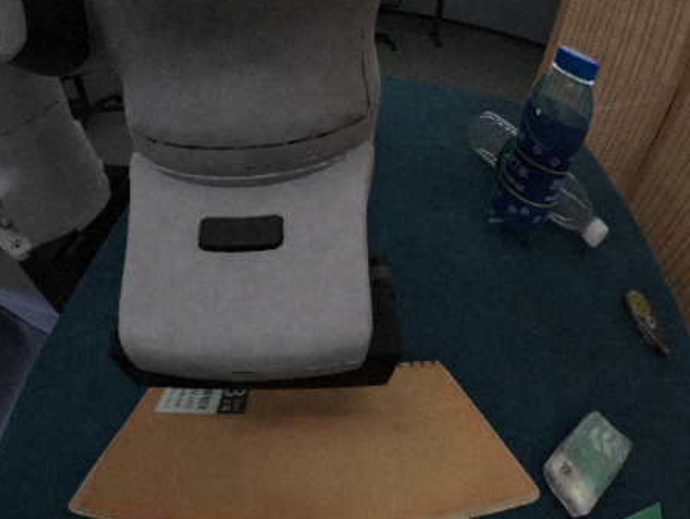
the blue capped bottle at (528,163)–the point at (186,75) distance: 33.2 cm.
estimated 3D distance, the point at (240,284) to the point at (540,315): 32.6 cm.
the blue capped bottle at (528,163) depth: 32.3 cm.
distance the point at (594,482) to the point at (276,383): 26.5 cm.
nearer item, the point at (540,315) vs the point at (240,284): The point at (240,284).
camera-to-point at (276,383) distance: 11.5 cm.
